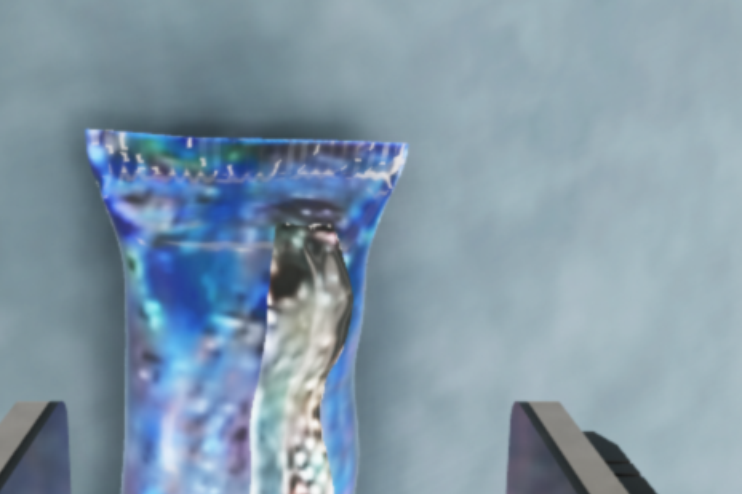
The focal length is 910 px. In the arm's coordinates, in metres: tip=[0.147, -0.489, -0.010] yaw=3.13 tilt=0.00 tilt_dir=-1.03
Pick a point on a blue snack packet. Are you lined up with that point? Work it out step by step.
Blue snack packet: at (239, 253)
Where the gripper would land: (291, 395)
Error right in the picture ≈ -0.009 m
Error up in the picture ≈ 0.027 m
Picture right, in the arm's axes = (cos(yaw), sin(yaw)) = (cos(3.13), sin(3.13)) = (-1.000, 0.012)
Picture up, in the arm's axes = (-sin(yaw), cos(yaw)) = (-0.012, -1.000)
Move = error right × picture right + error up × picture up = -0.009 × (-1.000, 0.012) + 0.027 × (-0.012, -1.000) = (0.009, -0.027) m
Target = tip + move = (0.147, -0.489) + (0.009, -0.027) = (0.156, -0.516) m
Distance to move = √(0.009² + (-0.027)²) = 0.028 m
Lined up (within 0.02 m)? 0.028 ≥ 0.02, so no
